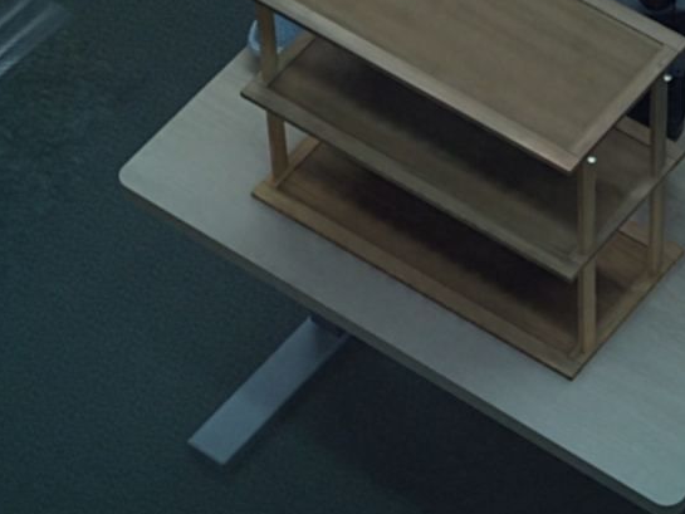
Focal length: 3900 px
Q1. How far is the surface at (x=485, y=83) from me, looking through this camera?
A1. 13.8 ft

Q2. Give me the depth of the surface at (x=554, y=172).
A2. 14.3 ft

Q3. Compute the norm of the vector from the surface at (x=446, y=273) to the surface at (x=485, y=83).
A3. 1.2 ft

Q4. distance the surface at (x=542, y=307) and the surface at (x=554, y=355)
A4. 0.2 ft

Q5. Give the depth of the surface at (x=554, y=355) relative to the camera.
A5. 14.6 ft

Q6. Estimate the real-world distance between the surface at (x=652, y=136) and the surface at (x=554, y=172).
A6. 0.4 ft

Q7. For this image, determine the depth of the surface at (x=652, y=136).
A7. 14.1 ft

